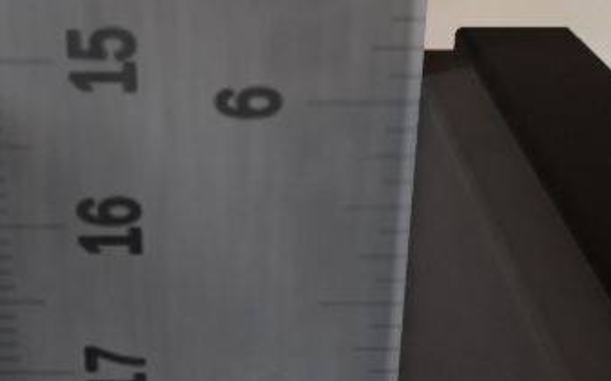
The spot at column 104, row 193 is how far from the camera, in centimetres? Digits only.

6.0

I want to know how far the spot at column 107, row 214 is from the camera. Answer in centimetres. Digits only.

6.1

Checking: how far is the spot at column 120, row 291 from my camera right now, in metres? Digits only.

0.063

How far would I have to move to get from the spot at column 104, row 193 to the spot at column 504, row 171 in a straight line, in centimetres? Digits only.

2.3

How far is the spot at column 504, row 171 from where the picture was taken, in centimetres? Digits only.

4.8

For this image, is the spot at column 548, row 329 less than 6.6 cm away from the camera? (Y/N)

Y

